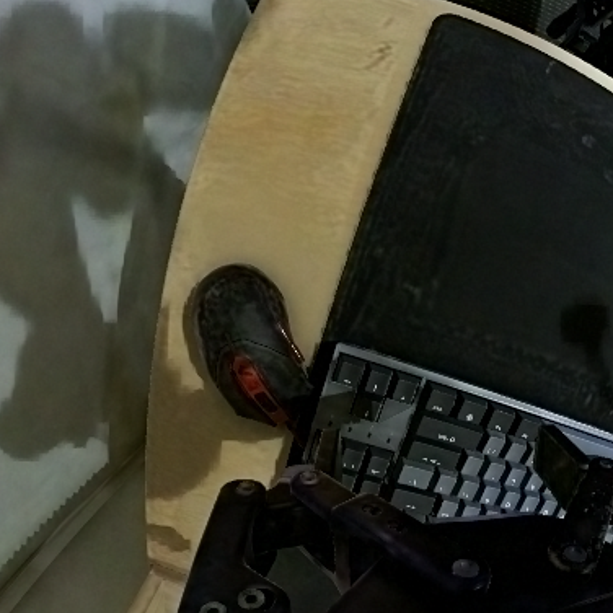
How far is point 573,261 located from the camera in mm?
243

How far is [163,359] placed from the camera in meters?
0.30

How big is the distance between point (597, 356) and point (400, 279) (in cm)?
17.4

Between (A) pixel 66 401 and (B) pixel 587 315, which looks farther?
(A) pixel 66 401

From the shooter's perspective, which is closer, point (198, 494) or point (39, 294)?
point (198, 494)

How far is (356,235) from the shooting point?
0.27m

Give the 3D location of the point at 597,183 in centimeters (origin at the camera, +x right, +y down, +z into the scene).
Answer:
(21.6, -11.0, 23.4)

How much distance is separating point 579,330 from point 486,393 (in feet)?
0.32

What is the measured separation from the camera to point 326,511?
89 millimetres

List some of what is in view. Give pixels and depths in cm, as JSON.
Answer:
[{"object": "black computer mouse", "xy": [250, 362], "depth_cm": 24.8}]

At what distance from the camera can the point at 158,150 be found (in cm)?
75.3

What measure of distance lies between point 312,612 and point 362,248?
33.5 centimetres

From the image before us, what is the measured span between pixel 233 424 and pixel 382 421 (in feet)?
0.39

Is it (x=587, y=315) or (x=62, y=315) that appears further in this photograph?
(x=62, y=315)

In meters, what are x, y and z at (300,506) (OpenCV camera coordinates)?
(-0.003, 0.057, 0.101)

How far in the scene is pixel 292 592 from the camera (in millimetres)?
295

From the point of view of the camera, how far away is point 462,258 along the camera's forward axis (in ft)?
0.84

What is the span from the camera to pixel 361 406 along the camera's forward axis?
0.809 ft
